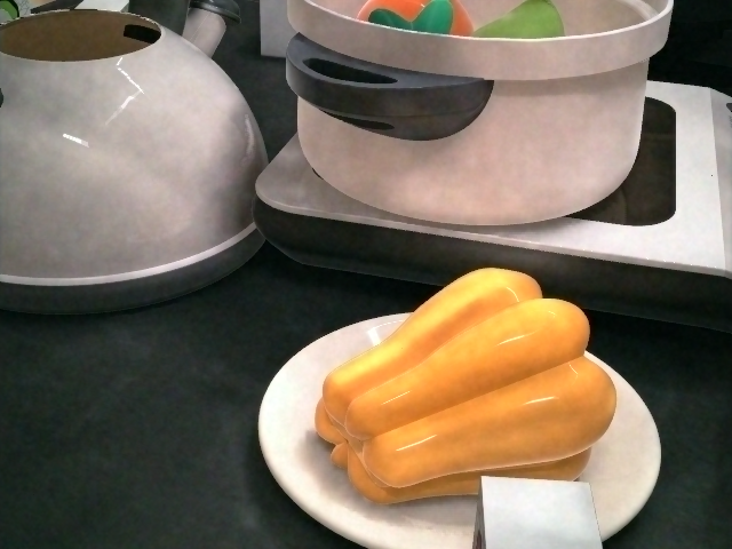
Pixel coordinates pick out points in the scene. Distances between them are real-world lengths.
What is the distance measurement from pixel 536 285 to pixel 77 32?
210 millimetres

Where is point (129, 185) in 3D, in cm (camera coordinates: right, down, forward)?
(-6.9, -2.6, 30.0)

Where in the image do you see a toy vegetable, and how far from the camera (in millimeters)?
(400, 410), 226 millimeters

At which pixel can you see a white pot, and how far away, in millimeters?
(451, 118), 265 millimeters

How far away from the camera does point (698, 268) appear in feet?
0.925

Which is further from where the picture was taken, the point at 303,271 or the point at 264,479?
the point at 303,271

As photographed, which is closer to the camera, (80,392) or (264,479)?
(264,479)

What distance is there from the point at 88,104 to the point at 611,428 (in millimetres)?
173

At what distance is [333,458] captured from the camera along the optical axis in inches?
9.64

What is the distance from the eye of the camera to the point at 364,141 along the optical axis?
287 millimetres

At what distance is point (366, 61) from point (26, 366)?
0.127m

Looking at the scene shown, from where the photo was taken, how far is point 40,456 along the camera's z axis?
0.840 ft

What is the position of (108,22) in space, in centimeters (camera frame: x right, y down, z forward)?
(-9.0, -8.8, 36.0)

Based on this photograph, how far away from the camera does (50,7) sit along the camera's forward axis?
23.48 inches

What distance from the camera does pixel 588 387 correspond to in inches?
8.84

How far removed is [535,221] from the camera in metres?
0.294

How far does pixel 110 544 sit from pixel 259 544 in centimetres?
3.3

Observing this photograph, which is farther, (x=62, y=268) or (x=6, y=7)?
(x=6, y=7)

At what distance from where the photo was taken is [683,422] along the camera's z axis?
0.905ft
